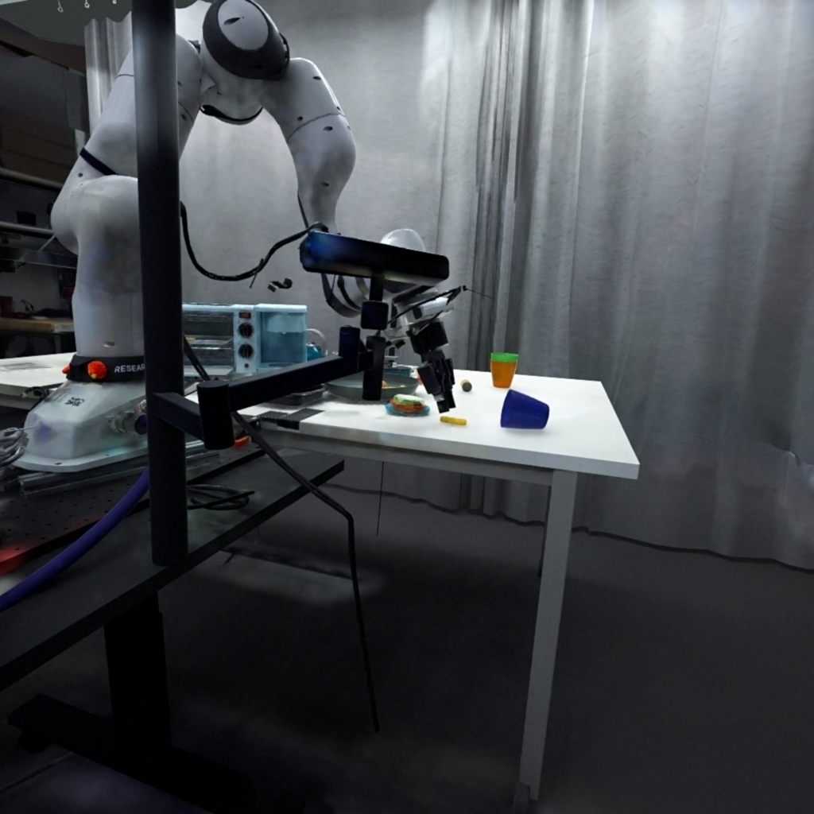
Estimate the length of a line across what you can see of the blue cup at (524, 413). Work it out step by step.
Physical span ≈ 6.6 cm
Endpoints: (519, 429), (530, 396)
Span in the image = √((530 - 519)² + (429 - 396)²) = 35 px
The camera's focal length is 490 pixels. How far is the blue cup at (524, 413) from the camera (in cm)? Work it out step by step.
Depth = focal length · physical span / span in the image = 490 · 6.6 / 35 = 92.4 cm
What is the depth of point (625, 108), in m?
1.875
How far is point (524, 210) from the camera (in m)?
2.025
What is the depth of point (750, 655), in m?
1.438
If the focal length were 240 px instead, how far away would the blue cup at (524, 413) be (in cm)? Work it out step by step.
Depth = focal length · physical span / span in the image = 240 · 6.6 / 35 = 45.3 cm
